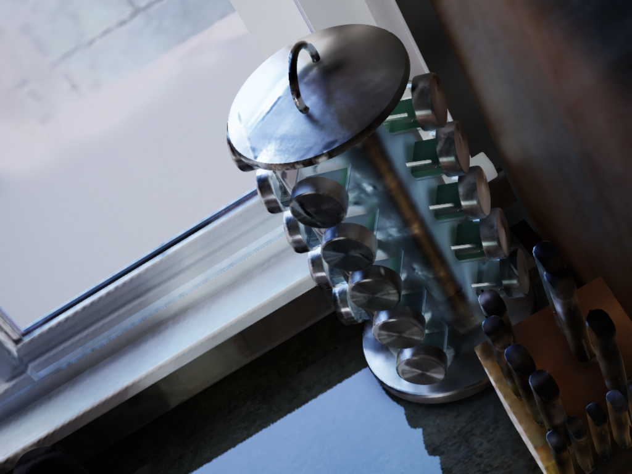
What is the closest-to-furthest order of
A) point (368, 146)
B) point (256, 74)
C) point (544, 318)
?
point (544, 318) → point (368, 146) → point (256, 74)

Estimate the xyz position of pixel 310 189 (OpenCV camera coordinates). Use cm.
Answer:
(-0.4, -3.7, 99.8)

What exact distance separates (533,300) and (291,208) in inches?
12.51

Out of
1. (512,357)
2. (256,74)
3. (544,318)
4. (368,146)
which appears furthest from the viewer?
(256,74)

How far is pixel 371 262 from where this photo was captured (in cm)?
105.2

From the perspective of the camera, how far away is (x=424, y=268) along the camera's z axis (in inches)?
44.18

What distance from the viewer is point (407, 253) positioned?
111.1cm

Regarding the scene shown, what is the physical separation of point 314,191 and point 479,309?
26.8cm

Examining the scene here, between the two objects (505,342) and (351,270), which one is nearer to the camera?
(505,342)

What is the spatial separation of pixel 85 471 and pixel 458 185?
502 millimetres

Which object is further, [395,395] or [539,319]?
[395,395]

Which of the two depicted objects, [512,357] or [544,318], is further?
[544,318]

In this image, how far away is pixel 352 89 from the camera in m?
1.02

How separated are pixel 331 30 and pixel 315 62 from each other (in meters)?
0.05

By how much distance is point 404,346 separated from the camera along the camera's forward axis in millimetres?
1134

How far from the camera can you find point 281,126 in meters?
1.03

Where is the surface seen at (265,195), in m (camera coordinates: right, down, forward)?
(-0.044, -0.036, 1.126)

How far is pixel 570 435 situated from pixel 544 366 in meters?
0.07

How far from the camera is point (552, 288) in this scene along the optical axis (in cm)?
82.4

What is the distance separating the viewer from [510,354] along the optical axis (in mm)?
814

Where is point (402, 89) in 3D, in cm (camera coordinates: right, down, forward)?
(6.9, -11.6, 100.6)

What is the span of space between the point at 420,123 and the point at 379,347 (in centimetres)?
30.8

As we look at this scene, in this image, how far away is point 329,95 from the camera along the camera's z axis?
3.366 ft
